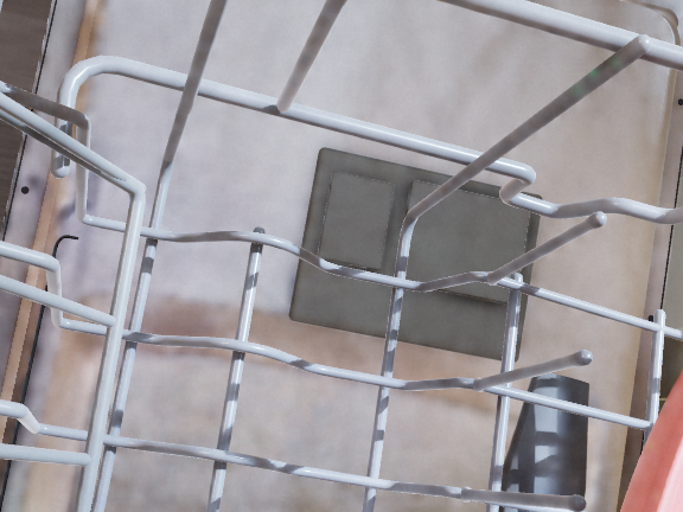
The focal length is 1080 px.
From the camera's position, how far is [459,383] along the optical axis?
1.015 feet

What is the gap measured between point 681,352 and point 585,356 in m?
0.584

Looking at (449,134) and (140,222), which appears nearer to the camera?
(140,222)

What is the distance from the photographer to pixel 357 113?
681mm

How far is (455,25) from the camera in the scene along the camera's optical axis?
0.700 meters

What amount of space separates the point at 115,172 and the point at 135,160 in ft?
1.418

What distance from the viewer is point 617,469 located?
69.5 centimetres

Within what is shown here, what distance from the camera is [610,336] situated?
70.2cm

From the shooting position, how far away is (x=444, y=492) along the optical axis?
0.302 meters

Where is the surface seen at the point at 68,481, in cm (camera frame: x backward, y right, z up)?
(-65.2, -16.5, -13.6)

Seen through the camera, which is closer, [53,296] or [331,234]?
[53,296]

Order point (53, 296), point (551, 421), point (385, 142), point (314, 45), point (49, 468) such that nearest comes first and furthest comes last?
point (53, 296) → point (314, 45) → point (385, 142) → point (551, 421) → point (49, 468)

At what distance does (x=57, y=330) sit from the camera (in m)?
0.630

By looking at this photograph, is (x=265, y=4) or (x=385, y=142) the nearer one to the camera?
(x=385, y=142)

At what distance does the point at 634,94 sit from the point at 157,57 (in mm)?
315

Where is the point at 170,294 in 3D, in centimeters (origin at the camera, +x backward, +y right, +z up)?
(-64.5, -10.2, -2.3)

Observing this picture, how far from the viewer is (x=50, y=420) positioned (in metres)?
0.630

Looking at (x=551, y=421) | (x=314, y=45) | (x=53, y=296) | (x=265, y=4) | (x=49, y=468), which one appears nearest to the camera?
(x=53, y=296)

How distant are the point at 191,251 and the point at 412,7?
0.212 metres

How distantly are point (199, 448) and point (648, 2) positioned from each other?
58.3cm

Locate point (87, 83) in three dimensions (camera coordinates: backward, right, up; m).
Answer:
(-0.648, -0.153, 0.103)

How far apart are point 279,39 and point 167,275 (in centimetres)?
16.3

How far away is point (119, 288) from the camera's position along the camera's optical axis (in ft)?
0.755
